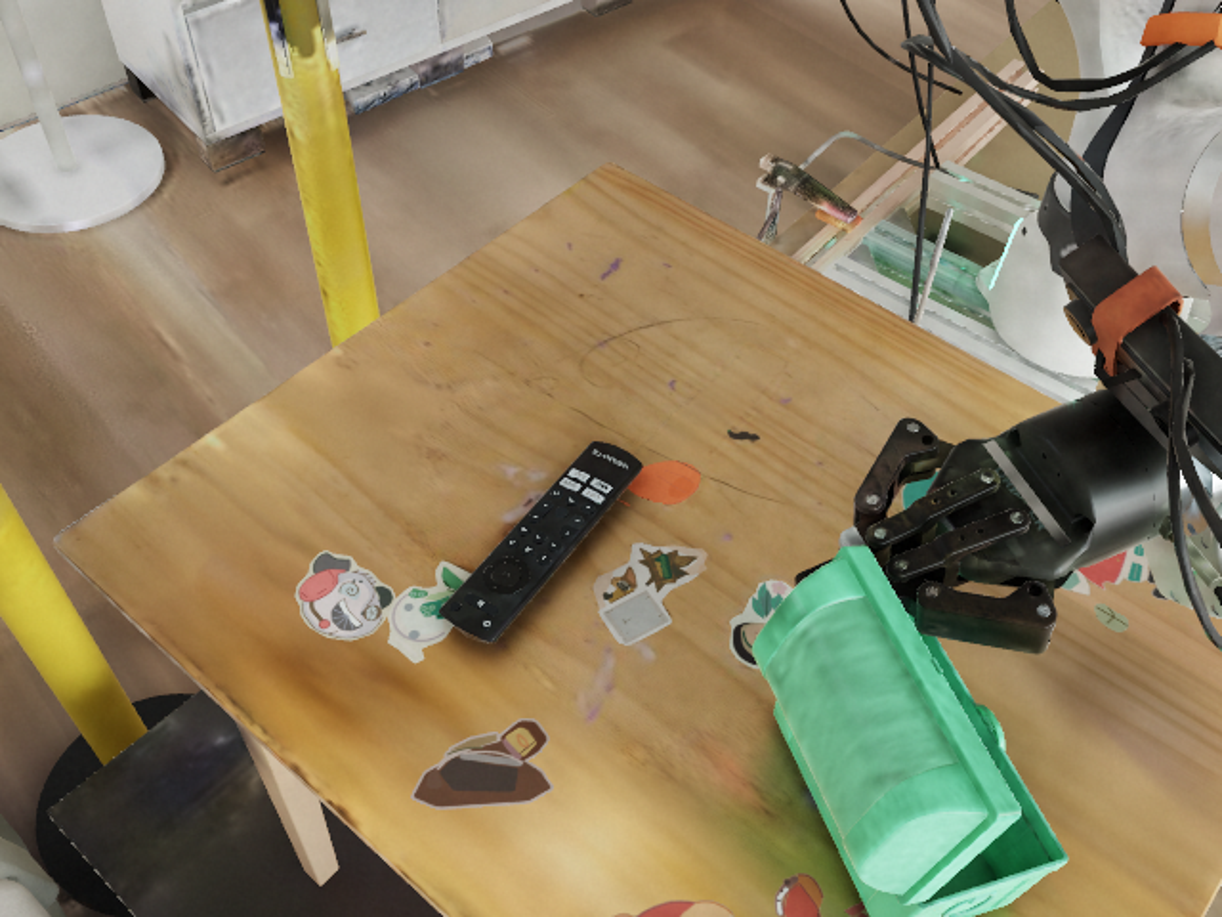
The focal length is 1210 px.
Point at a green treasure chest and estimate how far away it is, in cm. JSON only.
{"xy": [911, 816], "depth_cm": 46.1}
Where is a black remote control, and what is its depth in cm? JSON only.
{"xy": [531, 553], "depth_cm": 68.9}
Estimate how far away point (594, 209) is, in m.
0.919
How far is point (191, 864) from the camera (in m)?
1.119
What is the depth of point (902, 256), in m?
1.163
